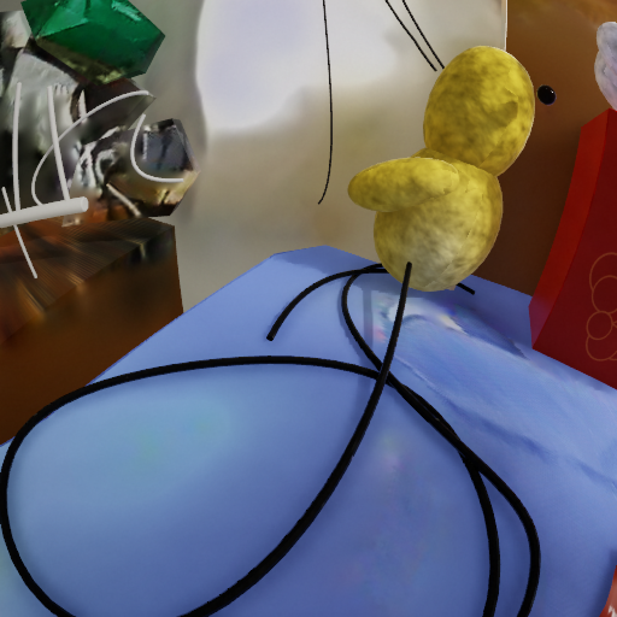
Input: camera to the black cable at (528,523) distance pls
A: 1.8 inches
B: 1.1 inches
C: 2.9 inches
Output: C
Input: Tell me the distance from the viewpoint to the spot at (486,224).
A: 7.1 inches
B: 1.8 inches
C: 0.9 inches
D: 3.6 inches
Output: A
Input: depth of the soft toy at (488,89)
A: 11.6 inches
B: 25.3 inches
C: 5.3 inches
Output: C
Input: What's the camera depth reading for the spot at (447,145)?
A: 6.8 inches
B: 11.4 inches
Output: A
